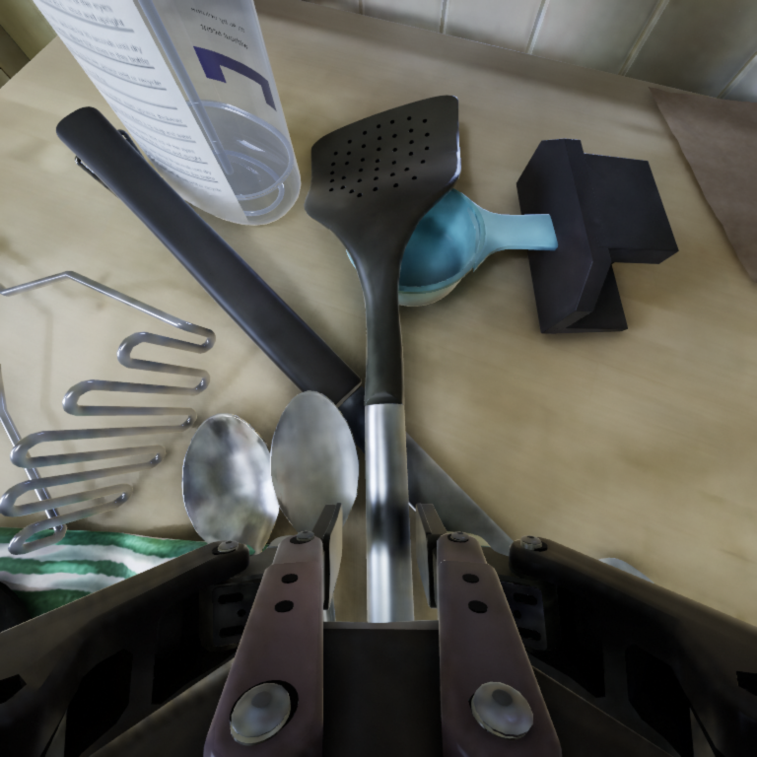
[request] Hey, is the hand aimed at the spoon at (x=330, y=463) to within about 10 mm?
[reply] no
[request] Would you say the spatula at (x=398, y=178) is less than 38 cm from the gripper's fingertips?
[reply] yes
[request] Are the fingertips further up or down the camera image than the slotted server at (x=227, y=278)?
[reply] down
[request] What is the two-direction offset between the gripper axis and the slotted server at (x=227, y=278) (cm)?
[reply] left: 7.7 / up: 11.5
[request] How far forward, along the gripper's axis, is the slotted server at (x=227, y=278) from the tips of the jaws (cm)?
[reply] 2.3
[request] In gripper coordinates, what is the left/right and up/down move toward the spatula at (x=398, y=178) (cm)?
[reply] right: 1.0 / up: 16.8
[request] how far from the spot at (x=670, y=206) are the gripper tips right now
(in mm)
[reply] 265
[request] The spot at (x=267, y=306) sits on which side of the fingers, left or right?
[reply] left
